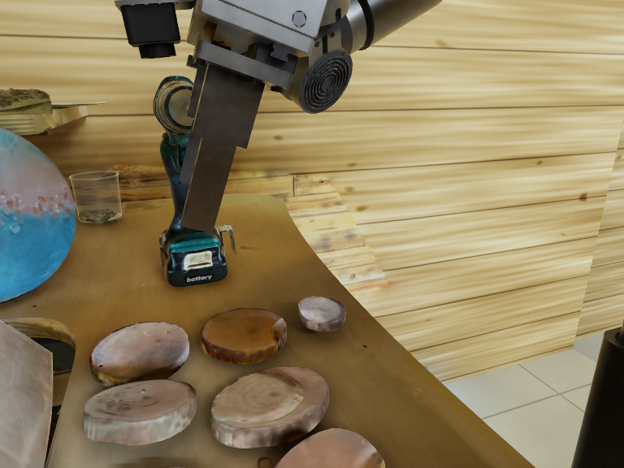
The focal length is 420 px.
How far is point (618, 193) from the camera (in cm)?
154.8
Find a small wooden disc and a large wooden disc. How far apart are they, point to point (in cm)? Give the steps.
Small wooden disc: pixel (332, 318), depth: about 34.9 cm
Large wooden disc: pixel (281, 421), depth: about 24.0 cm
Offset in the image plane: about 5.1 cm
Depth offset = 34.9 - 24.0 = 10.9 cm
Total distance = sqrt(offset in the image plane^2 + depth offset^2) = sqrt(5.1^2 + 10.9^2) = 12.0 cm
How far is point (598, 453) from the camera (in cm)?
40.8
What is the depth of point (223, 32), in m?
0.17
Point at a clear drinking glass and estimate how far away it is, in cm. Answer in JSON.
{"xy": [89, 197], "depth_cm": 65.0}
